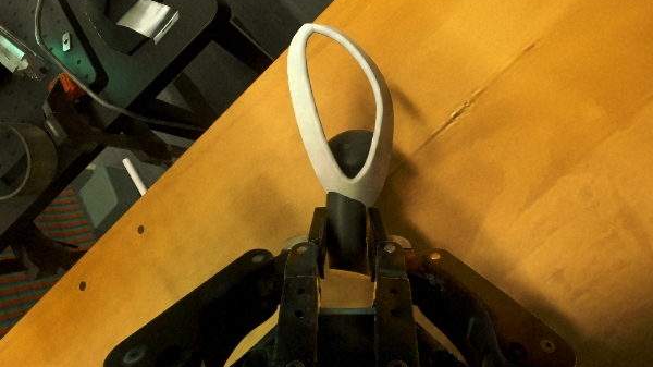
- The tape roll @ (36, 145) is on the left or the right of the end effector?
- It's left for the tape roll @ (36, 145).
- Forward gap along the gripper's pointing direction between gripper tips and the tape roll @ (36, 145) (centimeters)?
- Looks like 14.4 cm.
